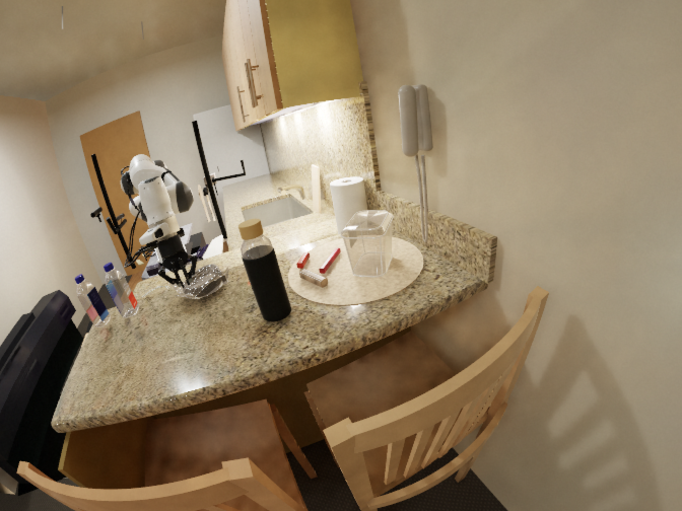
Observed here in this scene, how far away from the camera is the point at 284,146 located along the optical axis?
2.24 m

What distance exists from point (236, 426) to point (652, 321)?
3.330ft

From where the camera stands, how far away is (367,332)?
590 millimetres

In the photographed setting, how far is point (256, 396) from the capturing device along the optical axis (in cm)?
101.0

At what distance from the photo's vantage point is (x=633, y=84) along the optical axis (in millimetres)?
221

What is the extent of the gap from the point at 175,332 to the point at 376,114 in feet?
2.92

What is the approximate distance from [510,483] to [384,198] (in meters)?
1.15

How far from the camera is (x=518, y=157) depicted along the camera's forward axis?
485 millimetres

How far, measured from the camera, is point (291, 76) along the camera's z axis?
815 mm

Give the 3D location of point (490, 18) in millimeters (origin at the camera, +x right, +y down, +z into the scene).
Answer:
(281, -450, 392)

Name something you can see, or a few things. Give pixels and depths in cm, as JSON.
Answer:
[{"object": "bar chair", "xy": [365, 414], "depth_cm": 74.9}, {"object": "wall cupboard door", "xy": [263, 23], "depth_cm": 71.2}, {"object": "black bottle", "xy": [262, 282], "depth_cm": 61.3}]

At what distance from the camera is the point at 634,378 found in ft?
1.05

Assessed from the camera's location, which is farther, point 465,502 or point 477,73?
point 465,502

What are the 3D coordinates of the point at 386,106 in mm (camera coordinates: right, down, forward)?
(138, -461, 843)

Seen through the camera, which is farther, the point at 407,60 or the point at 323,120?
the point at 323,120

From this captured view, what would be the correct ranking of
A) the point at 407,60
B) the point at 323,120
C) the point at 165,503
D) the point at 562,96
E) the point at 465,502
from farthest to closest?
the point at 323,120, the point at 465,502, the point at 407,60, the point at 562,96, the point at 165,503

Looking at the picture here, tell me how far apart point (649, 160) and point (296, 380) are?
117.4 centimetres

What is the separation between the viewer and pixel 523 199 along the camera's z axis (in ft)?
1.67
